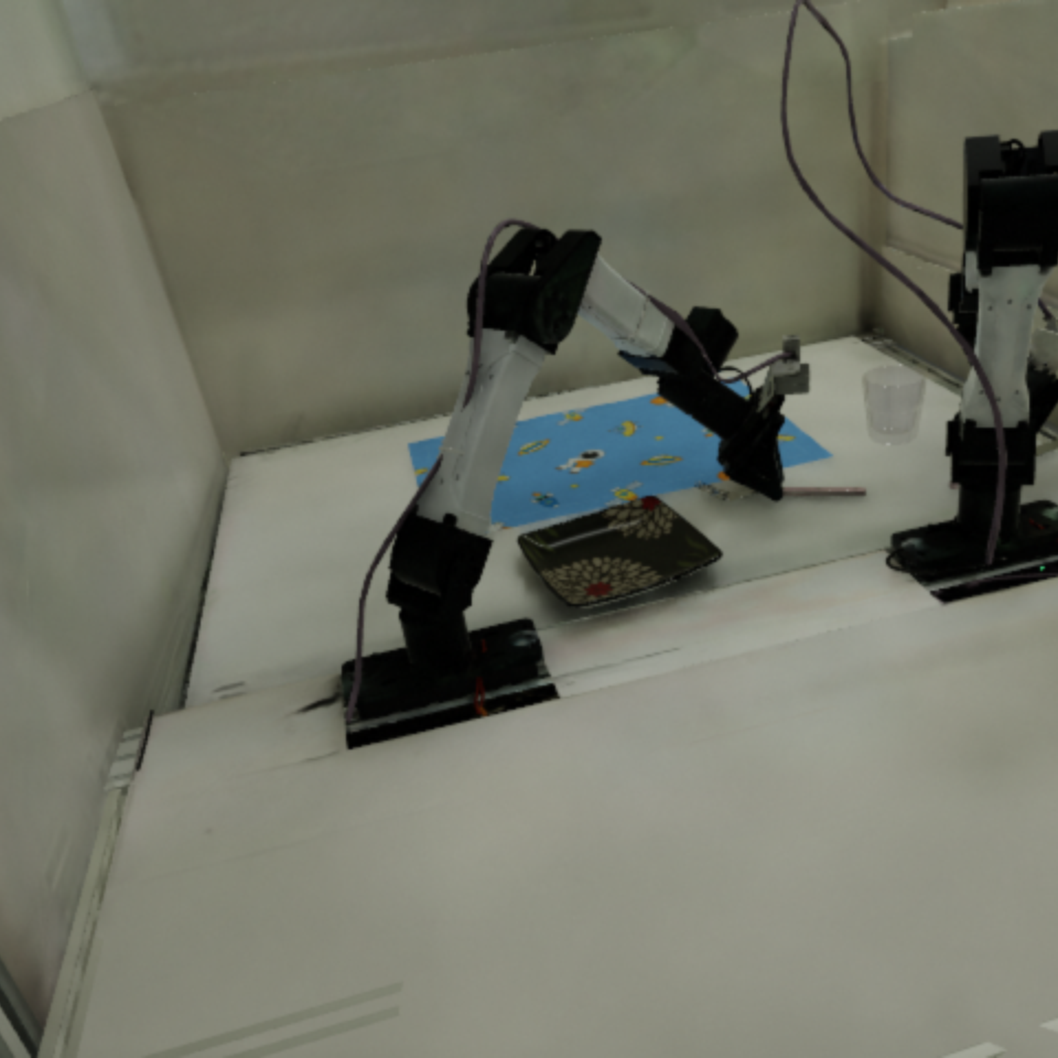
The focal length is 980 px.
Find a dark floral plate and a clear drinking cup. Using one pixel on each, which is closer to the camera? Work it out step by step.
Dark floral plate: pixel (666, 543), depth ≈ 116.8 cm
Clear drinking cup: pixel (898, 402), depth ≈ 131.4 cm
Depths: 116.8 < 131.4
Answer: dark floral plate
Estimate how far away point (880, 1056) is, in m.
0.598
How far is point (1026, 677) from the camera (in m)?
0.890
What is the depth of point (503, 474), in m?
1.418
